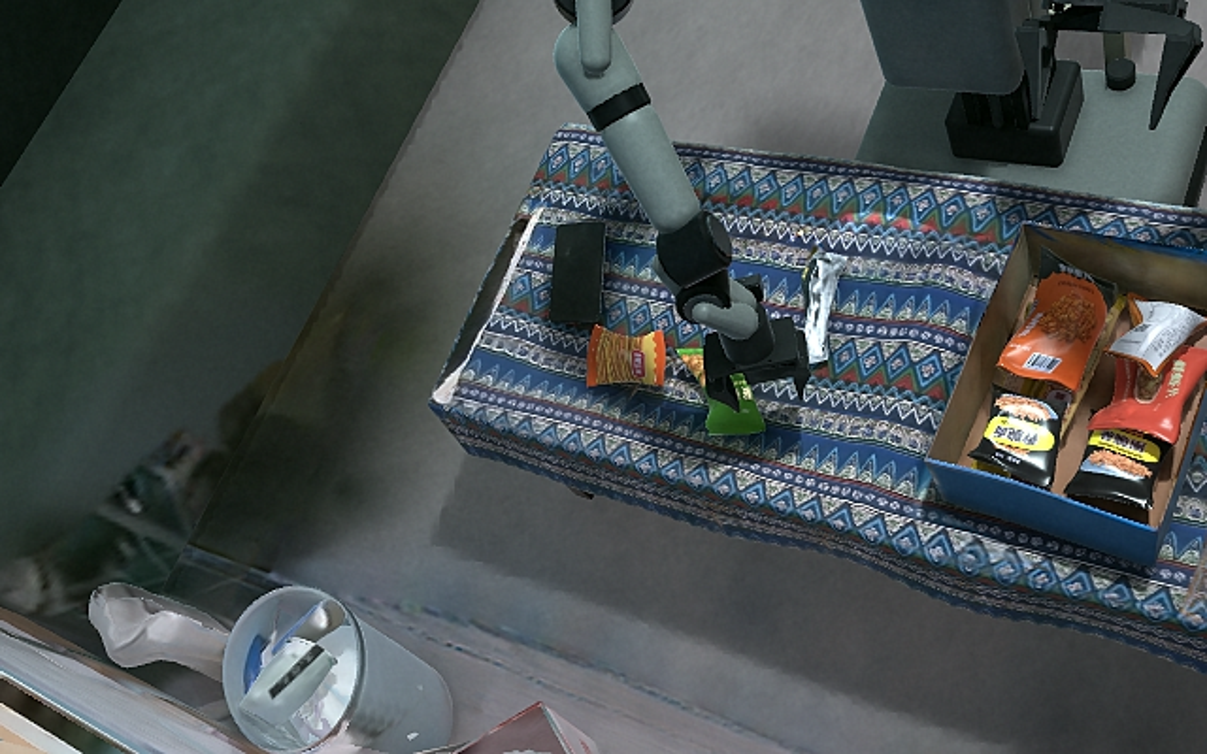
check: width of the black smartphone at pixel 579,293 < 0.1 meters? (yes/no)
Yes.
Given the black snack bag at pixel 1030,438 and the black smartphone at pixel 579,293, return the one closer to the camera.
black snack bag
